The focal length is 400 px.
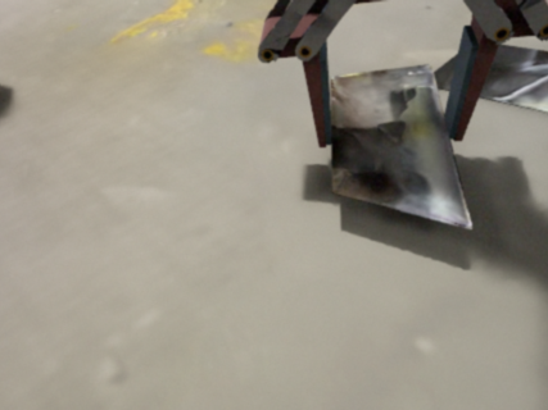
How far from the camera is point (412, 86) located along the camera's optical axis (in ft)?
0.860

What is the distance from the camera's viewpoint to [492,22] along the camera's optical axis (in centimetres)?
16.9

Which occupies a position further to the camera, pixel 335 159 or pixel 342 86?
pixel 342 86

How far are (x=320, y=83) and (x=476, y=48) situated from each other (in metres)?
0.075

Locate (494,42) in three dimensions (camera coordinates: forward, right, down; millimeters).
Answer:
(181, 101, -75)

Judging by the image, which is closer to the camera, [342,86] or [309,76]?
[309,76]

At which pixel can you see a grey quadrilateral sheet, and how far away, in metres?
[389, 96], 0.260 metres

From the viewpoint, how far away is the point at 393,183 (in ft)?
0.700

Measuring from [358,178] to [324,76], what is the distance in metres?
0.058

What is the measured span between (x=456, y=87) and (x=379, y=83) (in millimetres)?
67

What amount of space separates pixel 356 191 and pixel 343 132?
0.049m

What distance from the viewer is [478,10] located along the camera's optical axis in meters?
0.166

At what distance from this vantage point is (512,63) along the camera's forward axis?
303 mm

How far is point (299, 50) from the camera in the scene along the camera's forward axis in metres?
0.188

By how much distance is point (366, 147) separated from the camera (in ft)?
0.768

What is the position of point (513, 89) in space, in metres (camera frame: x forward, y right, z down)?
(0.285, 0.174, -0.084)

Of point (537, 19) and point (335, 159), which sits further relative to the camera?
point (335, 159)

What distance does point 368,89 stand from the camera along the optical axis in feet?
0.883
